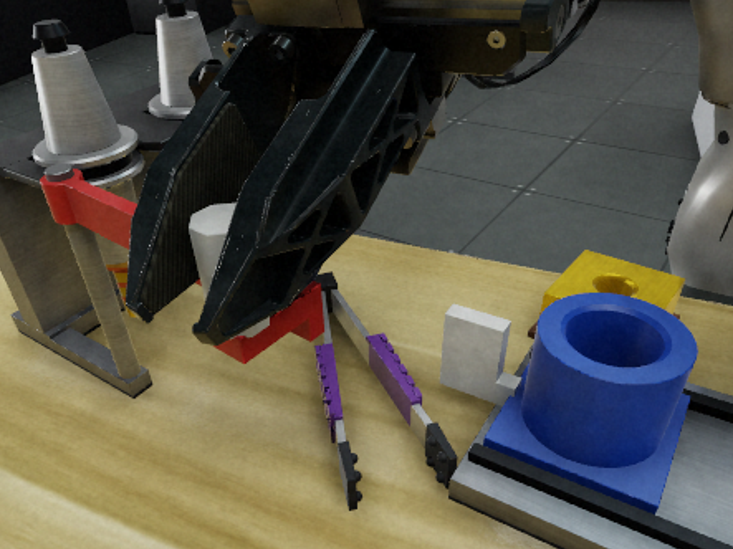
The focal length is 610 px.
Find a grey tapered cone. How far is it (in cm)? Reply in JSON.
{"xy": [93, 126], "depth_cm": 24.6}
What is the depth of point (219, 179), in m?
0.14
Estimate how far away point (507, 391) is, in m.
0.24
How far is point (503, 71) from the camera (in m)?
0.13
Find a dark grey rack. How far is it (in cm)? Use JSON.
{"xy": [47, 252], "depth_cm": 29.6}
